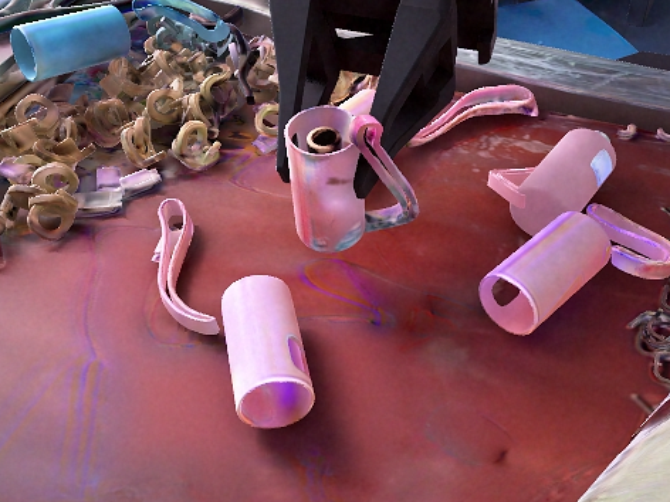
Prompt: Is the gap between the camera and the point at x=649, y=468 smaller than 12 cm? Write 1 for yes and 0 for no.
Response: 0

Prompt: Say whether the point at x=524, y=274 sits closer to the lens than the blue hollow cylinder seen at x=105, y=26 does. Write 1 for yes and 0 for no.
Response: 1

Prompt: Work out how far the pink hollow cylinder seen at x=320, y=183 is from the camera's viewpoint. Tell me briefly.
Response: It's about 33.7 cm away.

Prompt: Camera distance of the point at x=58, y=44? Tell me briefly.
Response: About 45.8 cm from the camera.

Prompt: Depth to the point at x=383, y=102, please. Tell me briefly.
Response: Approximately 33.4 cm.

